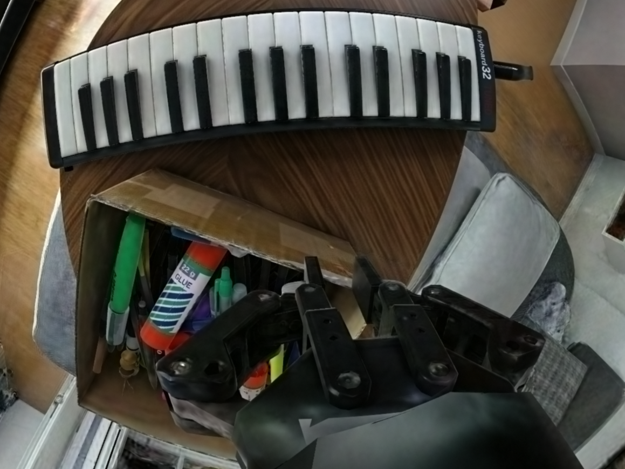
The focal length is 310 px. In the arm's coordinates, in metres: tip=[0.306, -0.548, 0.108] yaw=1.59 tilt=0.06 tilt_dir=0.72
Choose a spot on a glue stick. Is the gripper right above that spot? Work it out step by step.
Glue stick: at (181, 293)
Where the gripper would land: (309, 215)
Gap right in the image: about -0.102 m
Gap up in the image: about -0.033 m
Image right, in the arm's axes = (cos(yaw), sin(yaw)) = (cos(1.59), sin(1.59)) = (-0.019, 1.000)
Image up, in the arm's axes = (-sin(yaw), cos(yaw)) = (-1.000, -0.019)
Move = gap right * image right + gap up * image up = -0.102 * (-0.019, 1.000) + (-0.033) * (-1.000, -0.019) = (0.035, -0.101) m
New position = tip + move = (0.306, -0.548) + (0.035, -0.101) = (0.341, -0.649) m
Length of the move = sqrt(0.035^2 + (-0.101)^2) = 0.107 m
Lined up (within 0.02 m)? 0.107 >= 0.02, so no
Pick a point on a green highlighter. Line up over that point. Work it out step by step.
Green highlighter: at (124, 287)
Where the gripper would land: (309, 215)
Gap right in the image: about -0.144 m
Gap up in the image: about -0.024 m
Image right, in the arm's axes = (cos(yaw), sin(yaw)) = (cos(1.59), sin(1.59)) = (-0.019, 1.000)
Image up, in the arm's axes = (-sin(yaw), cos(yaw)) = (-1.000, -0.019)
Move = gap right * image right + gap up * image up = -0.144 * (-0.019, 1.000) + (-0.024) * (-1.000, -0.019) = (0.027, -0.144) m
New position = tip + move = (0.306, -0.548) + (0.027, -0.144) = (0.333, -0.692) m
Length of the move = sqrt(0.027^2 + (-0.144)^2) = 0.147 m
Lined up already (within 0.02 m)? 0.147 >= 0.02, so no
